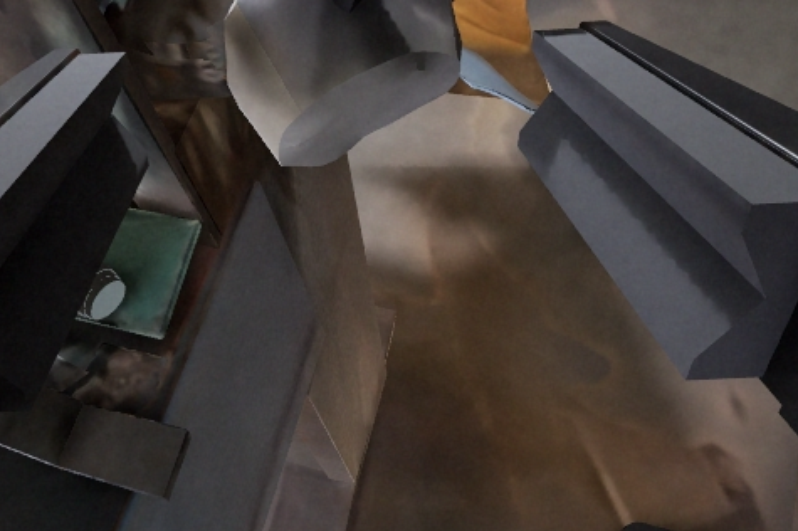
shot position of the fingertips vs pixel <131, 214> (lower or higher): Higher.
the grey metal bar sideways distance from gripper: Left: 141 mm.
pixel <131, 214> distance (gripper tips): 308 mm.
